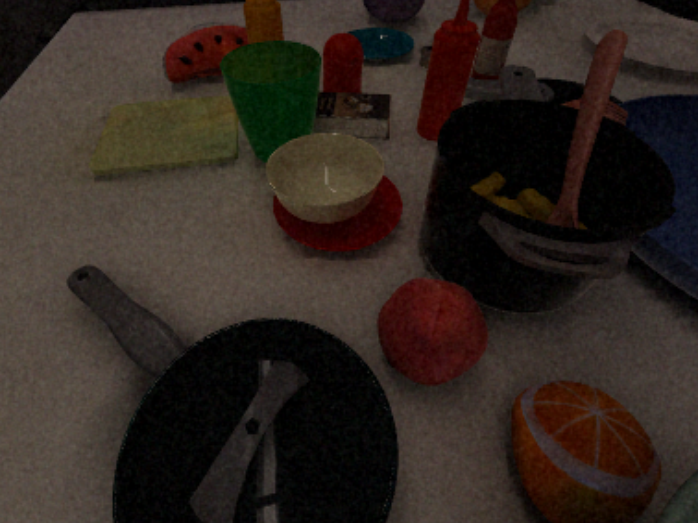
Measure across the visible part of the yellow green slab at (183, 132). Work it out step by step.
Physical span ≈ 12.6 cm
Edges: (98, 141), (238, 127)
Apparent span = √((238 − 98)² + (141 − 127)²) = 141 px
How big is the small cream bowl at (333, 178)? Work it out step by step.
Physical span ≈ 7.9 cm
Edges: (266, 178), (381, 178)
Apparent span = 381 − 266 = 115 px
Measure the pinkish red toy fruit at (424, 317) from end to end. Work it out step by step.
Physical span ≈ 5.0 cm
Edges: (406, 281), (455, 378)
Apparent span = √((455 − 406)² + (378 − 281)²) = 109 px
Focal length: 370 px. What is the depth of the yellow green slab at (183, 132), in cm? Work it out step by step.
Depth = focal length × physical span ÷ apparent span = 370 × 12.6 ÷ 141 = 33.1 cm
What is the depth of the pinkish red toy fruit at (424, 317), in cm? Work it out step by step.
Depth = focal length × physical span ÷ apparent span = 370 × 5.0 ÷ 109 = 17.0 cm
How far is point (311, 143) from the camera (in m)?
0.283
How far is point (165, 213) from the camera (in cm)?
28.6
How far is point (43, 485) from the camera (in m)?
0.169
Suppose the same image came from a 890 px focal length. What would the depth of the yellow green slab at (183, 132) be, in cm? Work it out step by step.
Depth = focal length × physical span ÷ apparent span = 890 × 12.6 ÷ 141 = 79.5 cm
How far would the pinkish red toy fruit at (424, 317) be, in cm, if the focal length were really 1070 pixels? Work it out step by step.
Depth = focal length × physical span ÷ apparent span = 1070 × 5.0 ÷ 109 = 49.1 cm
